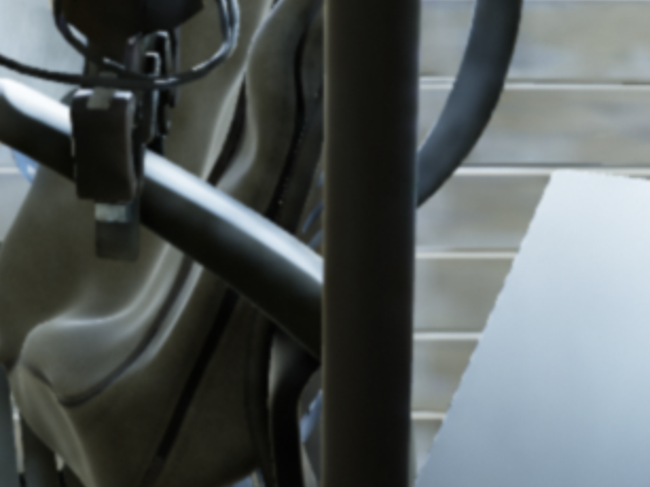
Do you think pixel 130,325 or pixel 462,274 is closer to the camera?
pixel 130,325
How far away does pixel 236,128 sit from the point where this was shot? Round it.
1.6 metres
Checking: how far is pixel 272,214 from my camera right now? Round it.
1.5 metres
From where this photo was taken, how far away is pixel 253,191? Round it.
1.5 metres
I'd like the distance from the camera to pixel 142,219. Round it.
1.3 metres
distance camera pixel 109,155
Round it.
1.3 metres
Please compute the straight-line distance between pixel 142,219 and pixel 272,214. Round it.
0.2 metres
